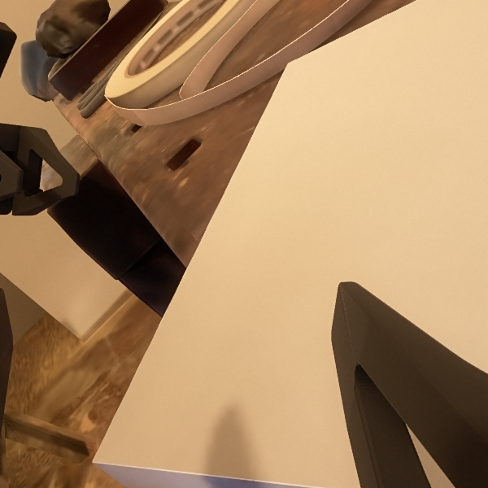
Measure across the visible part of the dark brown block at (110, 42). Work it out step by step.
Real size ≈ 4.3 cm
Edges: (98, 30), (120, 51)
Size in the image = √((120 − 98)² + (51 − 30)²) = 30 px
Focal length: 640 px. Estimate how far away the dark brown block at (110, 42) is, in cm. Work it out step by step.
Distance from the camera = focal length × real size ÷ size in the image = 640 × 4.3 ÷ 30 = 91.7 cm
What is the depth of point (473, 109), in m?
0.226
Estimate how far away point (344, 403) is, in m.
0.112
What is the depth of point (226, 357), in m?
0.222
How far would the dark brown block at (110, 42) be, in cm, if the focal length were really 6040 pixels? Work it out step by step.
Distance from the camera = focal length × real size ÷ size in the image = 6040 × 4.3 ÷ 30 = 865.7 cm
